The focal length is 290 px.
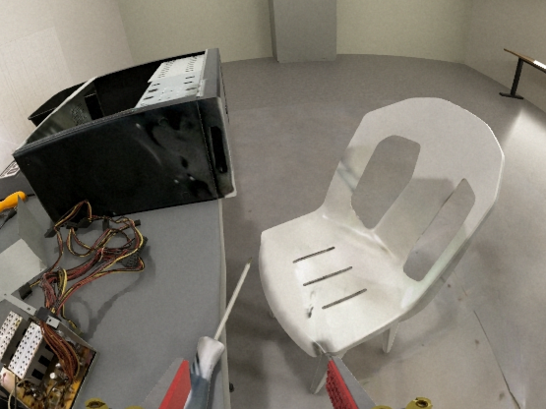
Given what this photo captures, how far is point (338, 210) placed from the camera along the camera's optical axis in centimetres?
83.4

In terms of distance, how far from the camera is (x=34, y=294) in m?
0.324

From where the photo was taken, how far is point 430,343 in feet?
2.986

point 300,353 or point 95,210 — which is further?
point 300,353

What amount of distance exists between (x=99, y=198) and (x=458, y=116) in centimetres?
74.8

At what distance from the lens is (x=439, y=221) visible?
139.0cm

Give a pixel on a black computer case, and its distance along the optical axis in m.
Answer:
[180, 106], 0.350 m

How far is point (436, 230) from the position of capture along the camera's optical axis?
1345mm

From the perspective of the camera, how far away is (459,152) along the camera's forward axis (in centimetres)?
56.1

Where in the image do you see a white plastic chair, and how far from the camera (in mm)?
[359, 318], 607 mm

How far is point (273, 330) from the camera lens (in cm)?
101.2

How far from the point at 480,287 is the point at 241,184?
140.8 centimetres

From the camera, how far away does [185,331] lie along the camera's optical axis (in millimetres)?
293

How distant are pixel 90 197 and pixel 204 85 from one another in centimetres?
25.9

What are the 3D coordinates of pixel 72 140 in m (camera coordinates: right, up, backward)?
(-0.288, 0.099, -0.340)

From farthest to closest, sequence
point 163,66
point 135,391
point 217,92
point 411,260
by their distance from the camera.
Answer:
point 411,260
point 163,66
point 217,92
point 135,391

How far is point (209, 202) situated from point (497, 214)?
5.781 feet

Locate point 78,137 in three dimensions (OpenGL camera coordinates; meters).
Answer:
(-0.277, 0.102, -0.340)

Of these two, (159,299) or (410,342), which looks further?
(410,342)
